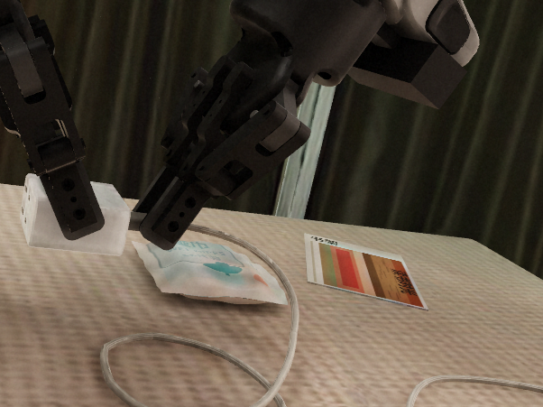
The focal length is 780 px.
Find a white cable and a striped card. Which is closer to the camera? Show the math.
White cable: pixel (233, 359), depth ≈ 42.6 cm
Striped card: pixel (384, 272), depth ≈ 65.5 cm
Depths: 42.6 < 65.5
Answer: white cable
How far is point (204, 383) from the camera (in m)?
0.40
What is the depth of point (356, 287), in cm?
59.9
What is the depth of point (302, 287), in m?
0.58
